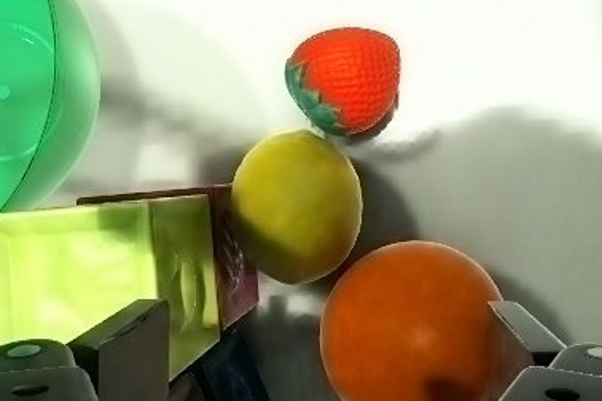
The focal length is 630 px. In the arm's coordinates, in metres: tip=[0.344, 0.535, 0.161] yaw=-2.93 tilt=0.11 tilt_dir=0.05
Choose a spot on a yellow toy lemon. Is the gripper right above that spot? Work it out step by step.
Yellow toy lemon: at (303, 231)
Where the gripper would land: (363, 270)
Gap right in the picture ≈ -0.022 m
Gap up in the picture ≈ 0.014 m
Picture right, in the arm's axes = (cos(yaw), sin(yaw)) = (cos(-2.93), sin(-2.93)) = (-0.978, -0.210)
Picture up, in the arm's axes = (-sin(yaw), cos(yaw)) = (0.210, -0.978)
Move = gap right × picture right + gap up × picture up = -0.022 × (-0.978, -0.210) + 0.014 × (0.210, -0.978) = (0.024, -0.009) m
Goal = tip + move = (0.344, 0.535) + (0.024, -0.009) = (0.368, 0.526) m
Distance to move = √(0.024² + (-0.009)²) = 0.026 m
Lined up (within 0.02 m)? 0.026 ≥ 0.02, so no
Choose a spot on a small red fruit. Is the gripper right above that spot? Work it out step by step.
Small red fruit: at (344, 69)
Where the gripper would land: (363, 270)
Gap right in the picture ≈ -0.008 m
Gap up in the picture ≈ 0.075 m
Picture right, in the arm's axes = (cos(yaw), sin(yaw)) = (cos(-2.93), sin(-2.93)) = (-0.978, -0.210)
Picture up, in the arm's axes = (-sin(yaw), cos(yaw)) = (0.210, -0.978)
Move = gap right × picture right + gap up × picture up = -0.008 × (-0.978, -0.210) + 0.075 × (0.210, -0.978) = (0.024, -0.072) m
Goal = tip + move = (0.344, 0.535) + (0.024, -0.072) = (0.368, 0.463) m
Distance to move = √(0.024² + (-0.072)²) = 0.076 m
Lined up (within 0.02 m)? 0.076 ≥ 0.02, so no
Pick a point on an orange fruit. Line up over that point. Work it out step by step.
Orange fruit: at (427, 381)
Where the gripper would land: (363, 270)
Gap right in the picture ≈ 0.023 m
Gap up in the picture ≈ -0.032 m
Picture right, in the arm's axes = (cos(yaw), sin(yaw)) = (cos(-2.93), sin(-2.93)) = (-0.978, -0.210)
Picture up, in the arm's axes = (-sin(yaw), cos(yaw)) = (0.210, -0.978)
Move = gap right × picture right + gap up × picture up = 0.023 × (-0.978, -0.210) + (-0.032) × (0.210, -0.978) = (-0.029, 0.026) m
Goal = tip + move = (0.344, 0.535) + (-0.029, 0.026) = (0.315, 0.561) m
Distance to move = √((-0.029)² + 0.026²) = 0.039 m
Lined up to begin with (within 0.02 m)? 0.039 ≥ 0.02, so no
